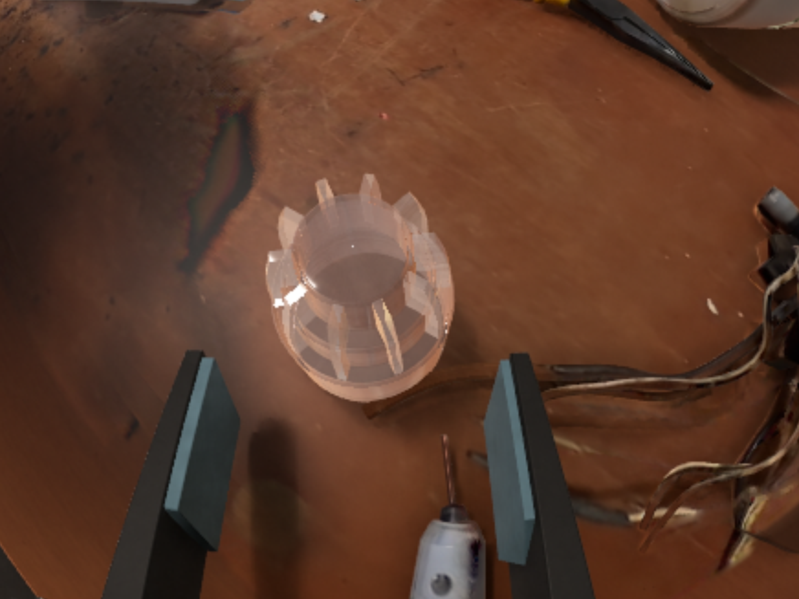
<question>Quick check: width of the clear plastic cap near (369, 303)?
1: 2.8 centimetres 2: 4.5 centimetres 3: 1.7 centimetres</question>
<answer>2</answer>
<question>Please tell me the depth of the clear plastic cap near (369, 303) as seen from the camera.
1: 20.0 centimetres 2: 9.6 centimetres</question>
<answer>2</answer>
